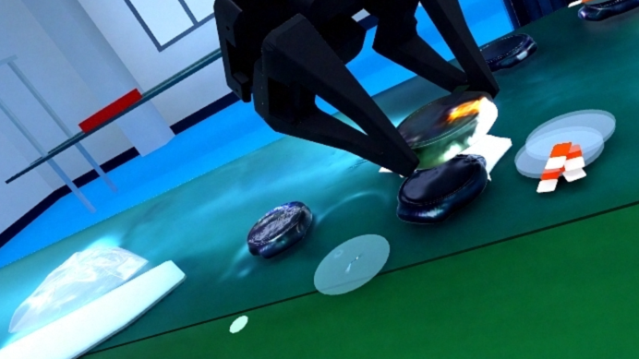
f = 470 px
Operator: Please estimate how far the white sheet at pixel (80, 336) lies from point (335, 316).
1. 708 mm 2. 399 mm 3. 224 mm 4. 1258 mm
Robot: 3. 224 mm
Operator: distance from camera to the white sheet at pixel (80, 336)?
1. 222 mm 2. 338 mm
Robot: 2. 338 mm
Operator: Is point (273, 238) further away from the camera than point (536, 322)?
1. Yes 2. No
Robot: 1. Yes
Operator: What's the distance from my viewpoint to point (475, 276)?
1. 111 mm 2. 64 mm 3. 193 mm 4. 335 mm
Robot: 3. 193 mm
Operator: Tell me the distance from the viewpoint to point (335, 316).
1. 425 mm 2. 111 mm 3. 217 mm 4. 57 mm
Robot: 3. 217 mm
Operator: What's the distance from my viewpoint to point (515, 246)?
1. 123 mm 2. 309 mm 3. 488 mm 4. 195 mm
Robot: 4. 195 mm
Operator: Could you tell me how far apart point (140, 208) and point (273, 238) really are?
1. 47 mm 2. 184 mm 3. 365 mm 4. 93 mm
Robot: 3. 365 mm
Operator: How far apart, point to point, are point (536, 322) and point (575, 327)? I need it in millimeters.
Robot: 12 mm
